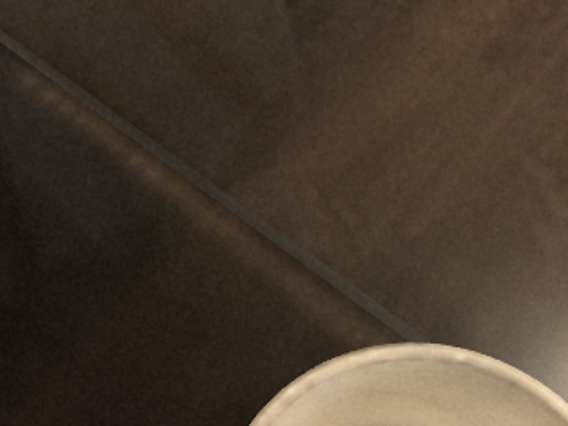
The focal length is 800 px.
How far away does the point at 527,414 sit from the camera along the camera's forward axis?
0.557ft

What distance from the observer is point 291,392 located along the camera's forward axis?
160 mm

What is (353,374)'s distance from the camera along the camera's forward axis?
17.0cm

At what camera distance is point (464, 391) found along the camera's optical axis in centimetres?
18.0

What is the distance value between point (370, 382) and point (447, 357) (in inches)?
0.91

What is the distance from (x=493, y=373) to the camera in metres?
0.162

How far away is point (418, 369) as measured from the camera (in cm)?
17.2

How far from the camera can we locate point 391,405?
20.7cm

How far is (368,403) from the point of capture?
20.3cm

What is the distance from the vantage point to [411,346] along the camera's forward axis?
16.5 cm

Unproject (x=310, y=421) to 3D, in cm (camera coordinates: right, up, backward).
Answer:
(0.7, -5.2, -19.7)

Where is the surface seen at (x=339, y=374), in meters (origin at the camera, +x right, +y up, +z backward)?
(0.011, -0.033, -0.165)

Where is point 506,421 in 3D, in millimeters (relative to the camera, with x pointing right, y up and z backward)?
(51, -48, -184)
